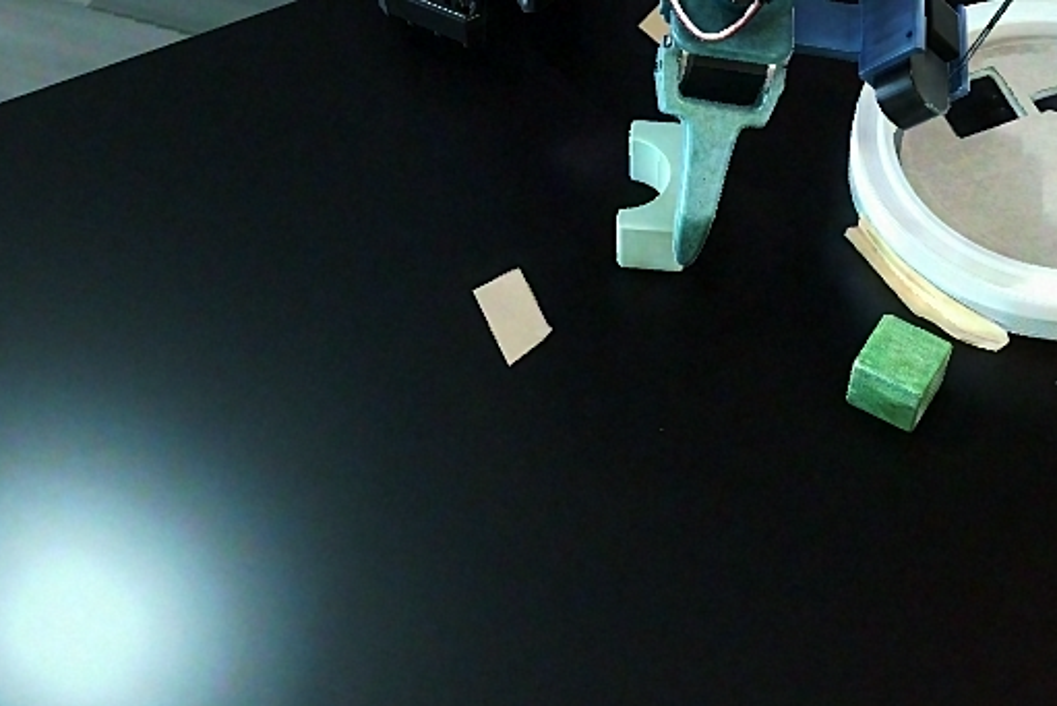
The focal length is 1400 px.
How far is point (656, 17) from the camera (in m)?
0.696
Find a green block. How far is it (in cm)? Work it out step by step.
Position in the image: (892, 386)
Edges: (876, 415), (920, 327)
Size in the image = sqrt((920 - 876)^2 + (415 - 327)^2) = 98 px
True size: about 3.9 cm
Depth = focal length * true size / size in the image = 1400 * 3.9 / 98 = 55.7 cm
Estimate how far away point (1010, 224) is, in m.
0.587
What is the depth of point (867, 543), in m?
0.533
